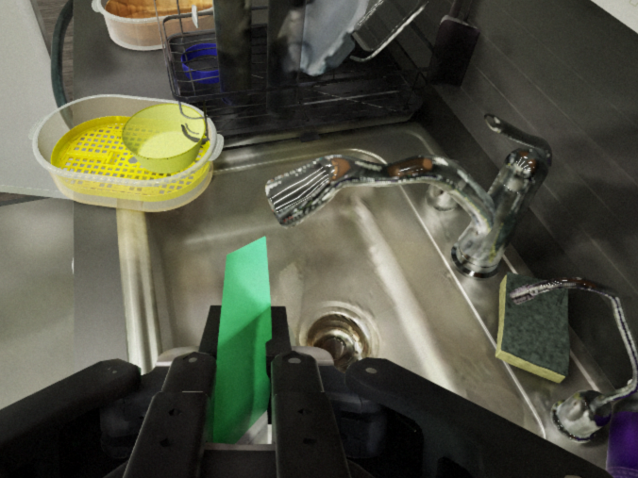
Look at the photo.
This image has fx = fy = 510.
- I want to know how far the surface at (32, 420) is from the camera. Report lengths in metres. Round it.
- 0.10 m
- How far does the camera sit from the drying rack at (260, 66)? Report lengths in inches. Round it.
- 35 in
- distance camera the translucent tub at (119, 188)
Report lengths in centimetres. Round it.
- 63 cm
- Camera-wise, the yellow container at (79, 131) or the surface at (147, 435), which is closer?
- the surface at (147, 435)
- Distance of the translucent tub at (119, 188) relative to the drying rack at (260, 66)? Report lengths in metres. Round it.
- 0.38 m
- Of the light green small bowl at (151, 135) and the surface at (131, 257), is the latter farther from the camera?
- nope
